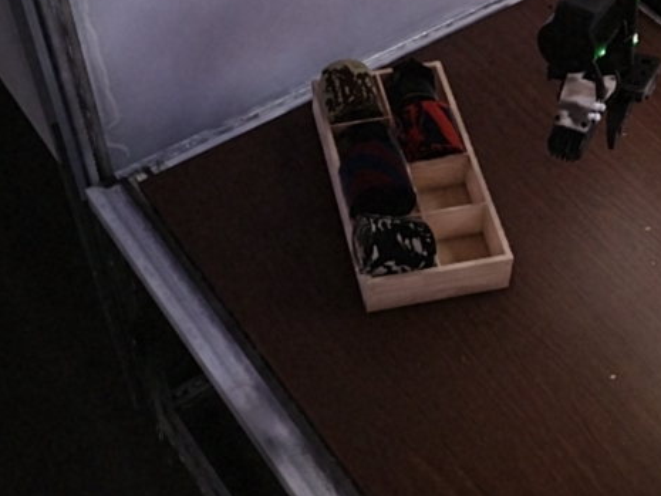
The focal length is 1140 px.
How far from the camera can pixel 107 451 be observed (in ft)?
6.509

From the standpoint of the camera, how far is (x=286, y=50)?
4.768 feet

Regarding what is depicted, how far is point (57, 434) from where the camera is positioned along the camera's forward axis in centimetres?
200.6

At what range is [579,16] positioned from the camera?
1.001 metres

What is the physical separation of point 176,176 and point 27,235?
1.012 m

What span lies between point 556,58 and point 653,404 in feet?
1.226

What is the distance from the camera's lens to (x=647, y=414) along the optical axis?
115.2 centimetres

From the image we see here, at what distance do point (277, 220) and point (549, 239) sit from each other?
1.020 ft

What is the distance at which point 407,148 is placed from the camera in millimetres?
1287

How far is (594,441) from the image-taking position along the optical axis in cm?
113.5

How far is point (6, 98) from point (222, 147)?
4.193 ft

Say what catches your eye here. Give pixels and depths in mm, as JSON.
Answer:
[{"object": "brown patterned tie", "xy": [344, 78], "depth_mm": 1327}]

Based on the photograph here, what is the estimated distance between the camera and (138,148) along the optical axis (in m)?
1.424

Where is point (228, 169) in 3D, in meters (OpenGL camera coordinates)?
(-0.122, 0.093, -1.360)

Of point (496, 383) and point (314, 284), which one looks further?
point (314, 284)

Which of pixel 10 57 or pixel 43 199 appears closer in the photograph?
pixel 10 57

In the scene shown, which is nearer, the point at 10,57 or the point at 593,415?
the point at 593,415

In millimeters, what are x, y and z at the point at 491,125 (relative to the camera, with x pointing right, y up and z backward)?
(198, 151, -1396)
